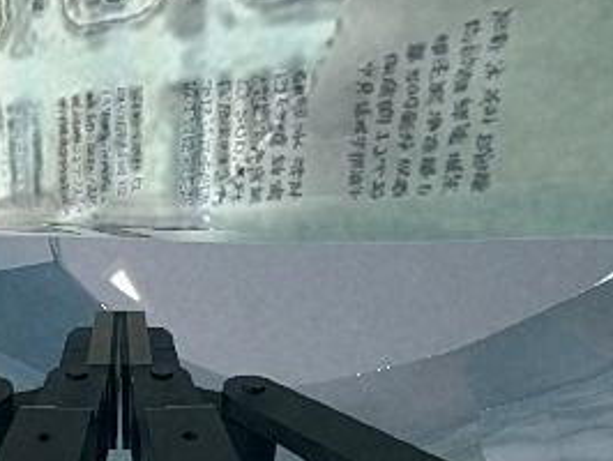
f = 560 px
**Depth of pixel x=445, y=93 from the viewer (centimeters)? Number only.**
13.3

**For this image, determine the depth of pixel x=47, y=208. Measure in centimeters. Number only.**
15.9

**i need the depth for pixel x=201, y=425
Measure in centimeters. Number only.**
8.4

**Work out how far pixel x=515, y=199 is from the camera's viewpoint. Measure in centimeters. Number only.**
13.0

